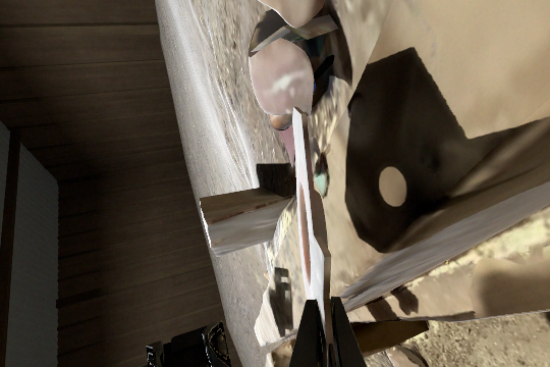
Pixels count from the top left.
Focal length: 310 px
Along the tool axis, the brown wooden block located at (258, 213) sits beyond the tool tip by 24 centimetres.
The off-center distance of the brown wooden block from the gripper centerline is 8 centimetres left.
